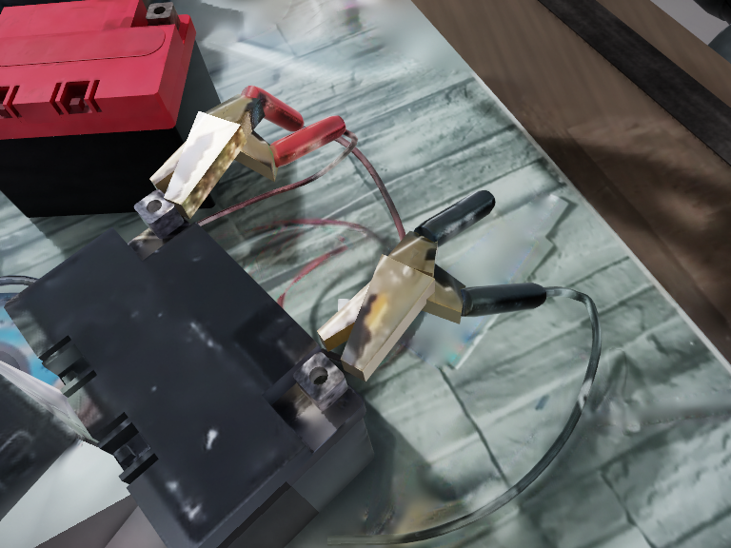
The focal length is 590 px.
1. At what distance from the camera does the black battery located at (183, 320) appear?
[A] 0.20 m [B] 0.08 m [C] 0.12 m
A
2. How far is the long dark strip located at (610, 31) from the red-handled clamp located at (222, 145)?
[A] 0.17 m [B] 0.27 m
B
3. i need the depth for the red-handled clamp located at (222, 145)
[A] 0.22 m [B] 0.85 m [C] 0.43 m
A
4. At what distance from the camera does the red battery located at (142, 39) appear?
[A] 0.27 m [B] 0.55 m
A
5. Which one is closer up, the long dark strip located at (610, 31) or the spot at (76, 502)?
[A] the spot at (76, 502) [B] the long dark strip located at (610, 31)
A
6. how far away is the spot at (56, 175) from the camera in this shot
[A] 0.30 m [B] 0.63 m [C] 0.14 m [D] 0.07 m
A
